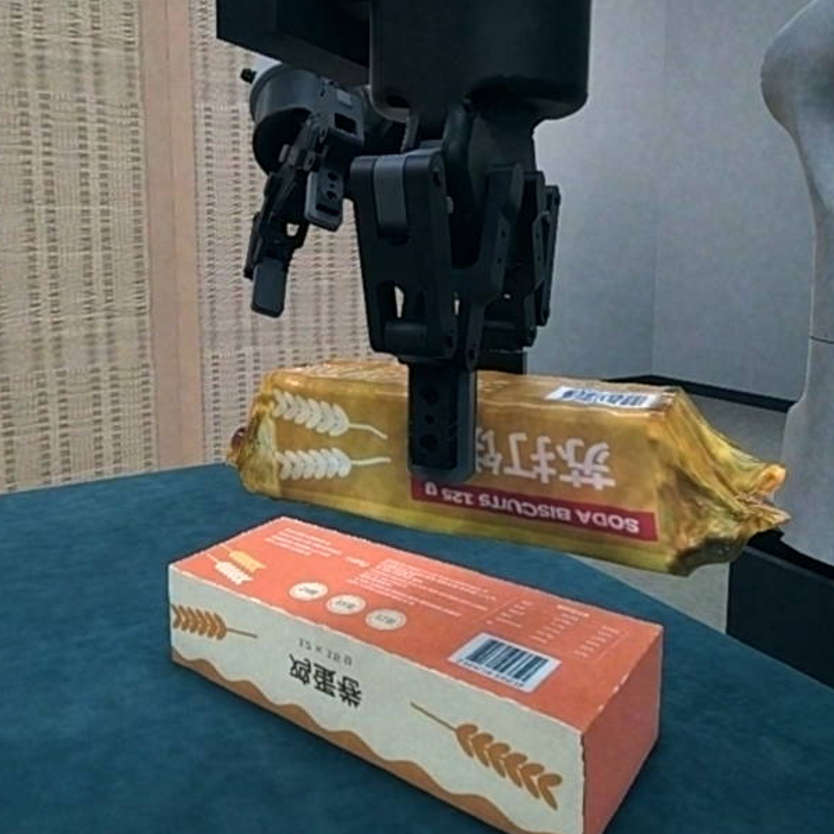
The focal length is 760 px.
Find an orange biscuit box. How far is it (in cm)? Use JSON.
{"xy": [551, 670], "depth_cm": 29.3}
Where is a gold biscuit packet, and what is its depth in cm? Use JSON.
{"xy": [596, 476], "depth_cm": 23.5}
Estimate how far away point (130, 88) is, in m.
1.030
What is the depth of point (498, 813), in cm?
27.9
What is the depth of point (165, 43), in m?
1.048
